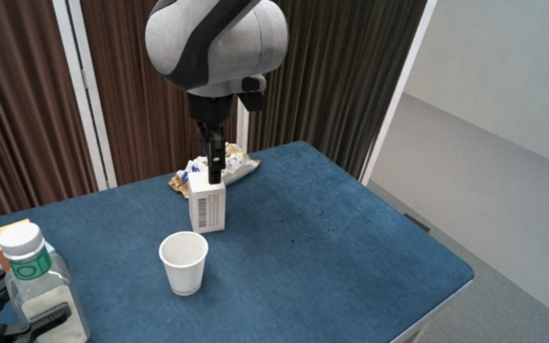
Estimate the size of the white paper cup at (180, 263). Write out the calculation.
Physical size ≈ 10.3 cm
Opposite edges: (174, 292), (187, 231)
Size in pixels = √((187 − 174)² + (292 − 231)²) = 62 px
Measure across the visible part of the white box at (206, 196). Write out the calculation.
Physical size ≈ 12.4 cm
Opposite edges: (206, 171), (208, 232)
Size in pixels = √((208 − 206)² + (232 − 171)²) = 61 px
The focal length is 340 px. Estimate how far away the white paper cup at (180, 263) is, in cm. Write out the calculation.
Distance from the camera = focal length × physical size / size in pixels = 340 × 10.3 / 62 = 56.5 cm
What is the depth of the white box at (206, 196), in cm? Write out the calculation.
Distance from the camera = focal length × physical size / size in pixels = 340 × 12.4 / 61 = 69.1 cm
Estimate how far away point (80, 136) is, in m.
0.877
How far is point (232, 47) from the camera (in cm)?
38.2
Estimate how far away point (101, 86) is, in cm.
84.7
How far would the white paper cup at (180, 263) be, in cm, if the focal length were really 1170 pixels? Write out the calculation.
Distance from the camera = focal length × physical size / size in pixels = 1170 × 10.3 / 62 = 194.4 cm
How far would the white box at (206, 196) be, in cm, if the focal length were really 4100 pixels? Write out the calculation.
Distance from the camera = focal length × physical size / size in pixels = 4100 × 12.4 / 61 = 833.4 cm
